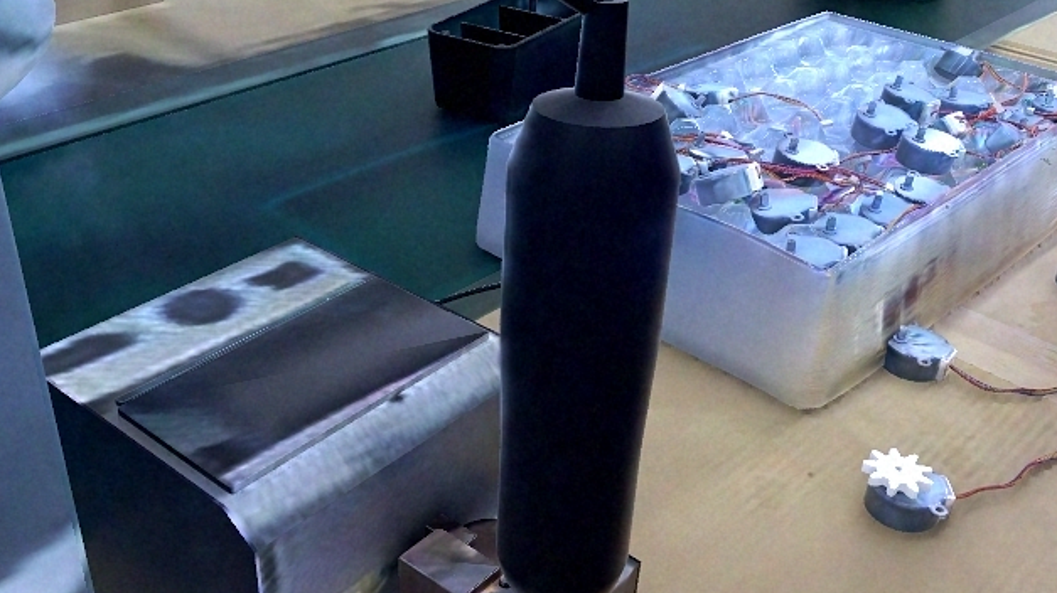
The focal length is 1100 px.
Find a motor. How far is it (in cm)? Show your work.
Location: (767, 209)
Opposite edges: (751, 214), (816, 197)
Apparent size = sqrt((816 - 751)**2 + (214 - 197)**2) = 67 px
True size ~ 4.1 cm
Depth = focal length * true size / apparent size = 1100 * 4.1 / 67 = 67.3 cm
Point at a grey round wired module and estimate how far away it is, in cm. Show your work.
Location: (919, 351)
Opposite edges: (888, 340), (948, 370)
Apparent size = sqrt((948 - 888)**2 + (370 - 340)**2) = 67 px
True size ~ 3.8 cm
Depth = focal length * true size / apparent size = 1100 * 3.8 / 67 = 62.4 cm
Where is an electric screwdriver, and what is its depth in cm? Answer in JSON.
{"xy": [587, 299], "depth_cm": 26.6}
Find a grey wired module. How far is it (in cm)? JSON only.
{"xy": [965, 66], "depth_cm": 88.5}
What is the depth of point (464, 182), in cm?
87.3
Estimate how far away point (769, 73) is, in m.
0.90
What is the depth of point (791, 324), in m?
0.61
